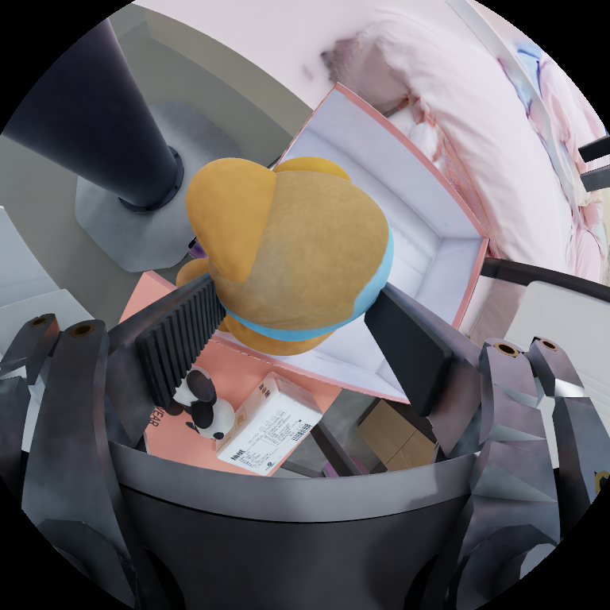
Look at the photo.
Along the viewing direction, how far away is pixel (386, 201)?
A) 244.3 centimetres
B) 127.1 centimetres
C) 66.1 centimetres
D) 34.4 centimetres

D

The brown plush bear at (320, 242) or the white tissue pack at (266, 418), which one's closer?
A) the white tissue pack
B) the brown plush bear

B

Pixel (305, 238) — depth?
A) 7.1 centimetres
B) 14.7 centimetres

A

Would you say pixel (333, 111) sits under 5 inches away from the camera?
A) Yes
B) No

B

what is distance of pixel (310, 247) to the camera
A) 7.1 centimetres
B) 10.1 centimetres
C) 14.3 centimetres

A

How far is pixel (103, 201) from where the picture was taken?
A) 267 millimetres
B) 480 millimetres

B

